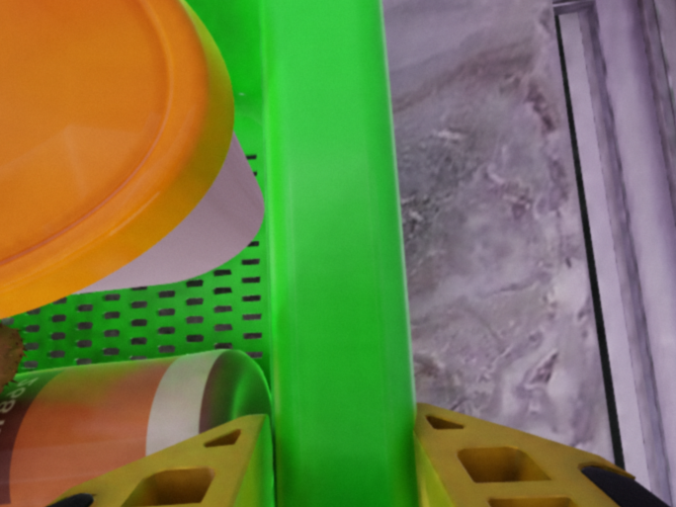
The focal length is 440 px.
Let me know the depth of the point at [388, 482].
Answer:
73 mm
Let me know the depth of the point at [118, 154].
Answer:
79 mm
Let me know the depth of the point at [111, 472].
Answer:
67 mm
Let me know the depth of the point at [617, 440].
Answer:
224 mm
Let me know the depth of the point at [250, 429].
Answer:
80 mm
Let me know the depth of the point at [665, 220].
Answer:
228 mm
